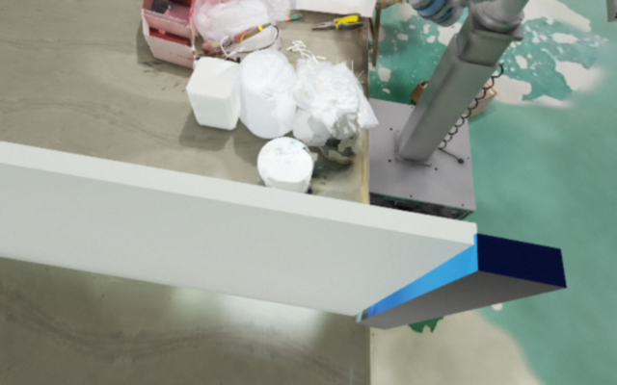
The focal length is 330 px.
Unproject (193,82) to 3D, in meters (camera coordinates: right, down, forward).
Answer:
(-0.300, -0.288, 0.848)

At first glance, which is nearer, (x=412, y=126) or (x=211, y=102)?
(x=211, y=102)

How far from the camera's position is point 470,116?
2094 millimetres

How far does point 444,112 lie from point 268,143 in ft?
2.466

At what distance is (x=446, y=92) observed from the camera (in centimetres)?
114.1

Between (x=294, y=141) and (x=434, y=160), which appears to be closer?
(x=294, y=141)

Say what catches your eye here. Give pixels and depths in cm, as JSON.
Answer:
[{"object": "open-top box", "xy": [159, 40], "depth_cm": 97.4}, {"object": "yellow black pliers", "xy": [341, 21], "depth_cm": 119.4}]

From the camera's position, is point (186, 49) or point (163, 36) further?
point (163, 36)

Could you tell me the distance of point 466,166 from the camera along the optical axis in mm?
1529

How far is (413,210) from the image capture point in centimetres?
156.0

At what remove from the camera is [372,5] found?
118.7 centimetres

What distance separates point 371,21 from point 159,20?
145.3cm

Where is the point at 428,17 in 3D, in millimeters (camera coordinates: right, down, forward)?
(257, -374, 695)

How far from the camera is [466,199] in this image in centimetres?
144.7

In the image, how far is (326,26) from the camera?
1.172 metres

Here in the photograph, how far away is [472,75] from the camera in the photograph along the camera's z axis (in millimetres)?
1063

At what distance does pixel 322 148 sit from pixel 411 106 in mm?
977

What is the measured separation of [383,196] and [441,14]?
34.16 inches
